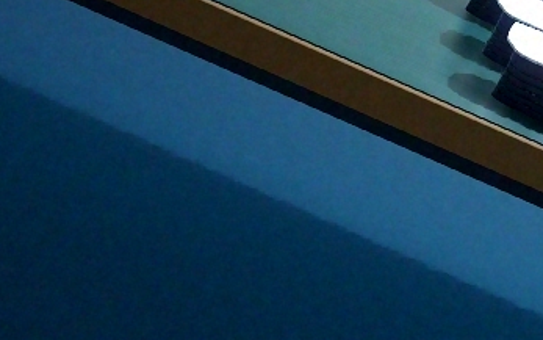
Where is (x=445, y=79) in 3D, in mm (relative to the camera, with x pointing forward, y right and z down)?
(2068, 171, -89)

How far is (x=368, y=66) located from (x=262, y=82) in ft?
0.512

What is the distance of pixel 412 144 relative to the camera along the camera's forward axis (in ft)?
6.909

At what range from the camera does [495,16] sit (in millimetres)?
2369

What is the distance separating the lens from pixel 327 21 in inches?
82.57

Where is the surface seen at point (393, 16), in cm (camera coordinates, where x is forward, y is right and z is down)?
(223.4, 13.0, -16.3)

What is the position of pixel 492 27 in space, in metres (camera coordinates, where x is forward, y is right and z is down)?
(2.382, 0.251, -0.162)

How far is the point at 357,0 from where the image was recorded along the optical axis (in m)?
2.235

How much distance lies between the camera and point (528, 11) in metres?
2.196

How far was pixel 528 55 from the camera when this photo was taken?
79.83 inches

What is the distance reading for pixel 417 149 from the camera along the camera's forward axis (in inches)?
82.93

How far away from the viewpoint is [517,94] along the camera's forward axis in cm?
204.2

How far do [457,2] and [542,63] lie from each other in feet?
1.388

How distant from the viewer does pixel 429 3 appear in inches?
93.10

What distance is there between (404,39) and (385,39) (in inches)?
1.53

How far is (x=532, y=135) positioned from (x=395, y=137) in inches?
6.48
